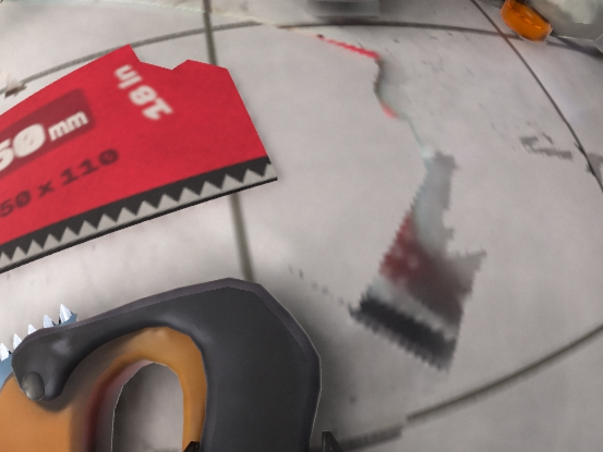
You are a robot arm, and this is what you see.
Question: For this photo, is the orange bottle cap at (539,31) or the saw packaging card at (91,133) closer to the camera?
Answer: saw packaging card

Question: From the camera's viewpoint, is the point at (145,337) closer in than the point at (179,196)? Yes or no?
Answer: Yes

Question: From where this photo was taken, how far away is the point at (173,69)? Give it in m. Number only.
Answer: 0.153

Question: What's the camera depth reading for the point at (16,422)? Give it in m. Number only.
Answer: 0.070

